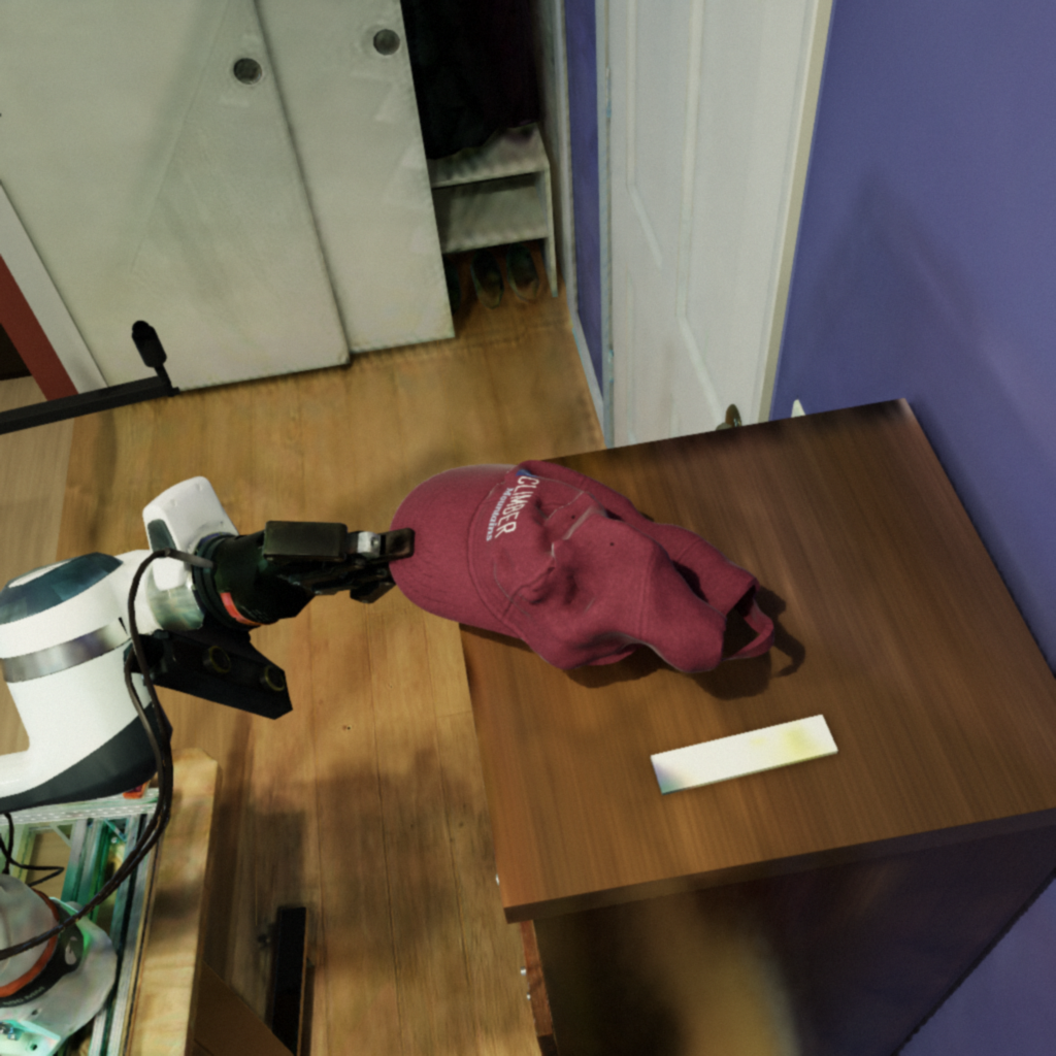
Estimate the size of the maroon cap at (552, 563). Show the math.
Actual size ≈ 28.8 cm
Edge pixels: (403, 499), (762, 653)
Size in pixels = sqrt((762 - 403)^2 + (653 - 499)^2) = 391 px
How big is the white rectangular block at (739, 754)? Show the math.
Actual size ≈ 12.3 cm
Edge pixels: (656, 775), (830, 733)
Size in pixels = sqrt((830 - 656)^2 + (775 - 733)^2) = 179 px
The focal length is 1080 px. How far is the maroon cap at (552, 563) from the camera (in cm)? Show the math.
Distance from the camera = focal length * actual size / size in pixels = 1080 * 28.8 / 391 = 79.5 cm
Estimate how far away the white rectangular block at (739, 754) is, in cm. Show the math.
Distance from the camera = focal length * actual size / size in pixels = 1080 * 12.3 / 179 = 74.2 cm
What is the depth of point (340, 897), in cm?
220.2
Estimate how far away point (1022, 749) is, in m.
0.73
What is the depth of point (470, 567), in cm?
75.6
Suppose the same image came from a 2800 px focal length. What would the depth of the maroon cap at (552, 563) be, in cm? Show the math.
Distance from the camera = focal length * actual size / size in pixels = 2800 * 28.8 / 391 = 206.2 cm
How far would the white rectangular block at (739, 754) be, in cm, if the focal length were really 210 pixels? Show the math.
Distance from the camera = focal length * actual size / size in pixels = 210 * 12.3 / 179 = 14.4 cm
